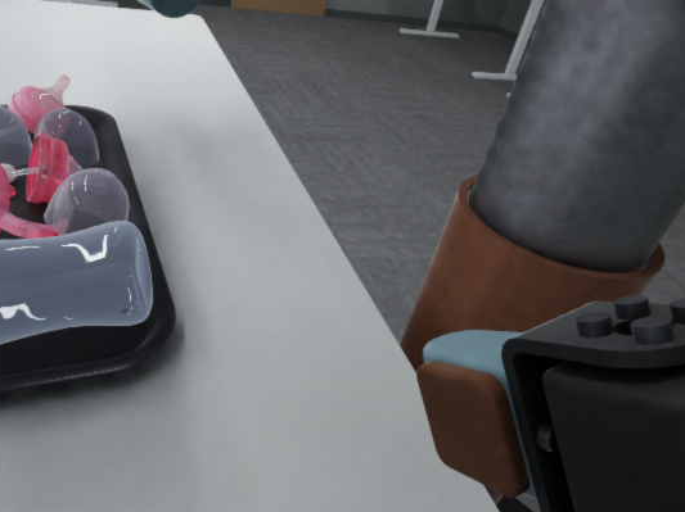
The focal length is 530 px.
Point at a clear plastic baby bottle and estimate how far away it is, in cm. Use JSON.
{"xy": [103, 281], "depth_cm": 31.5}
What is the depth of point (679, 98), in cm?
29.9
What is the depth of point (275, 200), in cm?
53.5
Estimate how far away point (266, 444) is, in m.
0.304
